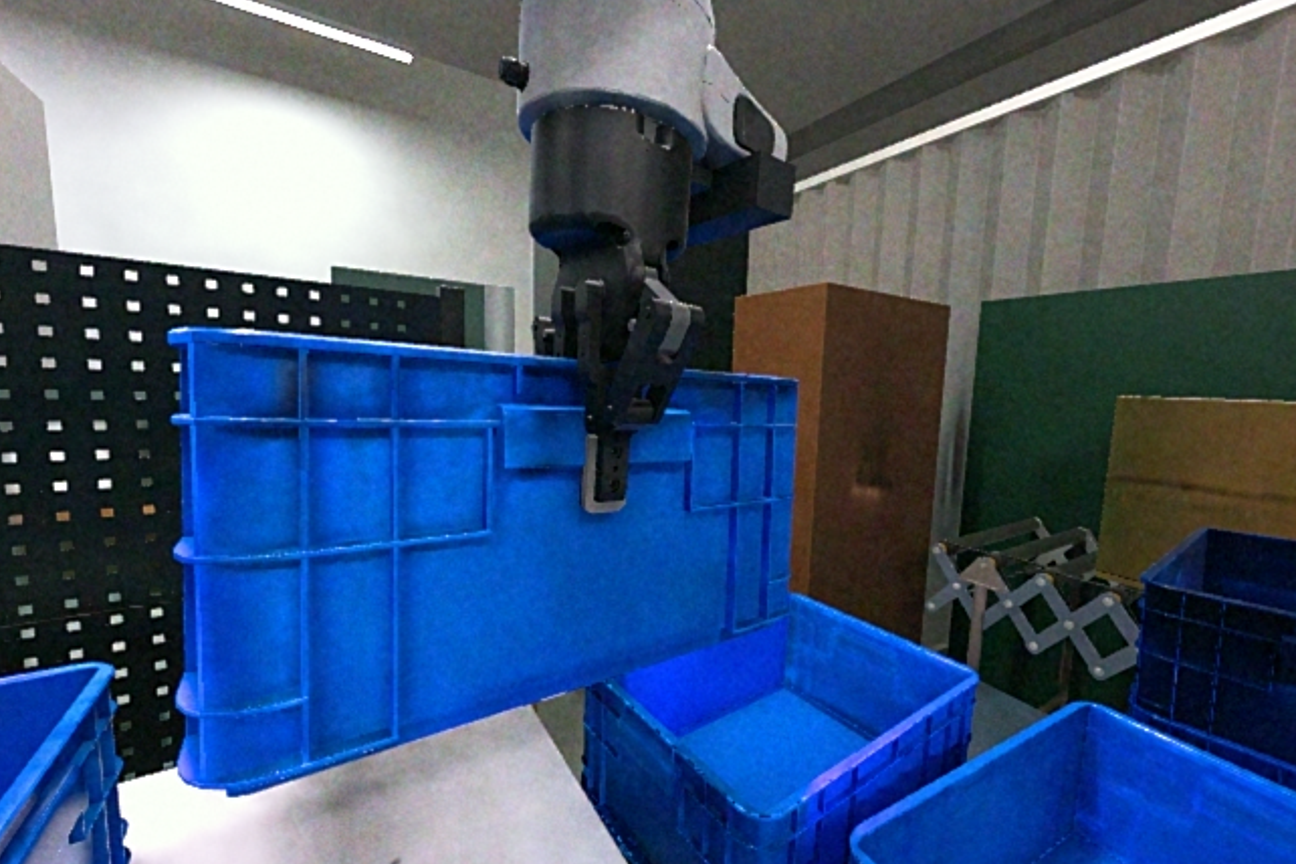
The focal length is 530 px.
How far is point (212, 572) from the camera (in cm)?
18.1
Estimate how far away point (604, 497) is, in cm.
24.9
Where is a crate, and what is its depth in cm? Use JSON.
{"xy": [451, 598], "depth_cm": 22.8}
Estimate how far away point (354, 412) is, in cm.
20.2
